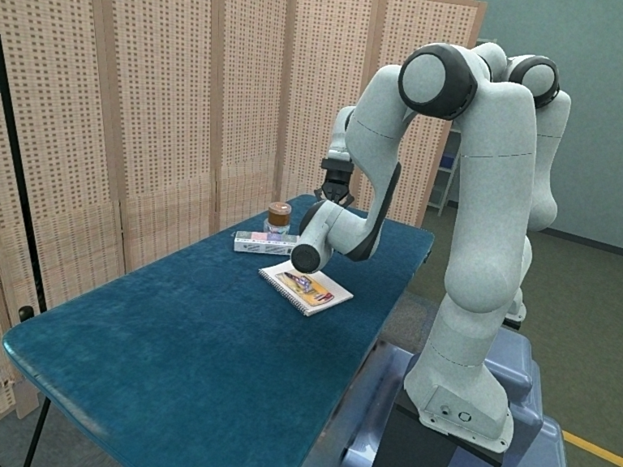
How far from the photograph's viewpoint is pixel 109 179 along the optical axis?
1.41 metres

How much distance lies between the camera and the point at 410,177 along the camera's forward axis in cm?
199.6

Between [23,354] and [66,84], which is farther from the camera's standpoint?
[66,84]

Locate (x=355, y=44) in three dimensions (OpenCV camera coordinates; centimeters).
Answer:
(22.1, -94.2, 179.5)

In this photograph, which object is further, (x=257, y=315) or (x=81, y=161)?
(x=81, y=161)

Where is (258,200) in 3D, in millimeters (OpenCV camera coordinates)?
(-318, -196, 2150)

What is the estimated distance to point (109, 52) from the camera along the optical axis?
1252 millimetres

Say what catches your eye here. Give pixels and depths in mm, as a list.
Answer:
- white spiral notebook (323, 281): 1127 mm
- light stand (3, 72): 829 mm

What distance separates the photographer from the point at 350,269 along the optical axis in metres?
1.24

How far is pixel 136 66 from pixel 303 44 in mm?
898

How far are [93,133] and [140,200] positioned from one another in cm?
33.8

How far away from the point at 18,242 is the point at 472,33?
2.02 meters

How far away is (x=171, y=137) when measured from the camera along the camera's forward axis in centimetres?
153.8

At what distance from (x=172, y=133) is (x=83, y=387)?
112.2 centimetres

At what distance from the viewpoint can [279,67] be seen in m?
1.92

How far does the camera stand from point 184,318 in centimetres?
90.2

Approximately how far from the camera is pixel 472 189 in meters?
0.58

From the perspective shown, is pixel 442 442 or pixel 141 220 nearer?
pixel 442 442
